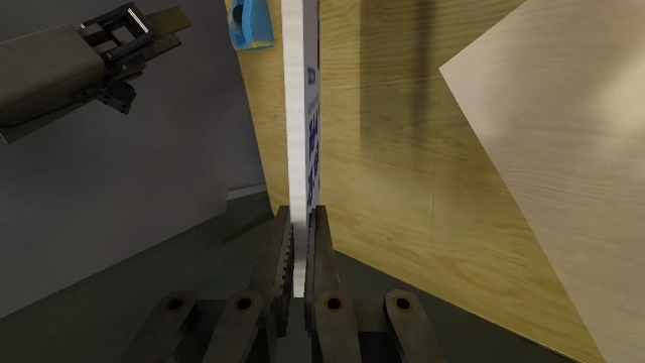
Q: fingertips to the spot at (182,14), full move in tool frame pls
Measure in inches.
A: 6.1 inches left; 4.2 inches up; 10.7 inches forward.
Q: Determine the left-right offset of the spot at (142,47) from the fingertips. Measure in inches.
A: 7.0 inches left.
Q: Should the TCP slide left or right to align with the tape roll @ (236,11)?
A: Left.
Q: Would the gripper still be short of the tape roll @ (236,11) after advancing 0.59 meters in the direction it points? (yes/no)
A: No.
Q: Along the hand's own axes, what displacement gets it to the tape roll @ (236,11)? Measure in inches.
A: 4.3 inches left; 4.5 inches up; 13.5 inches forward.
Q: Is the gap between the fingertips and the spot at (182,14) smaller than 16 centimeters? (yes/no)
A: No.
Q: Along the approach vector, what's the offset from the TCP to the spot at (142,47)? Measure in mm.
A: ~213 millimeters.
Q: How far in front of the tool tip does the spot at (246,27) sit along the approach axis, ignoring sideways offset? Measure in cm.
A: ~33.5 centimeters.
